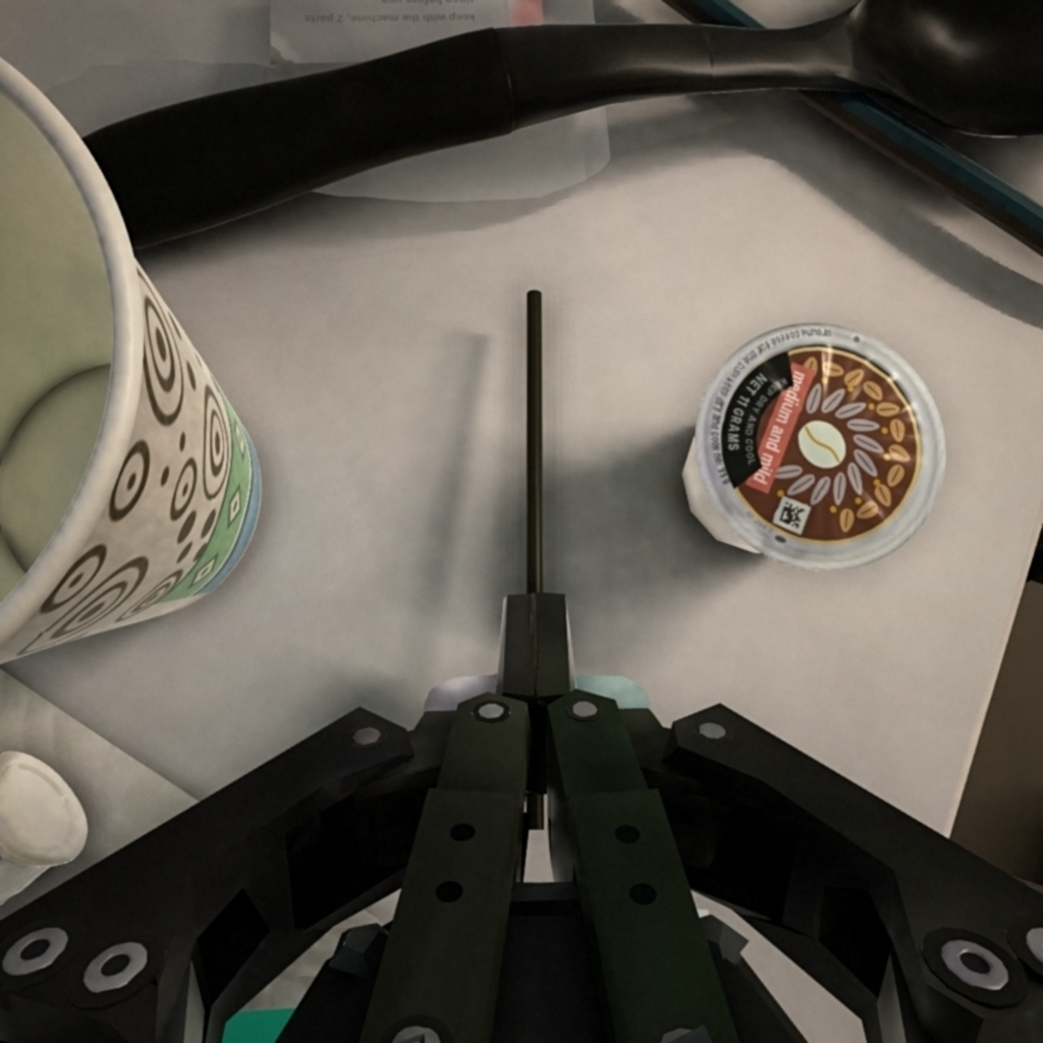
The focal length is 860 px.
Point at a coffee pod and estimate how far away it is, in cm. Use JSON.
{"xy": [793, 459], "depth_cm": 17.0}
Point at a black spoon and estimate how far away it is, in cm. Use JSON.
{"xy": [196, 174], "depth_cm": 19.6}
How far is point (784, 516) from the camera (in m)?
0.169
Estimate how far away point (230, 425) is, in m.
0.167
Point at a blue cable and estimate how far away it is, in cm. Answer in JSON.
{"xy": [843, 107], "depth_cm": 21.2}
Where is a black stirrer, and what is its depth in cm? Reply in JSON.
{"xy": [531, 334], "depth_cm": 20.0}
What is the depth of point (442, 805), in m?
0.108
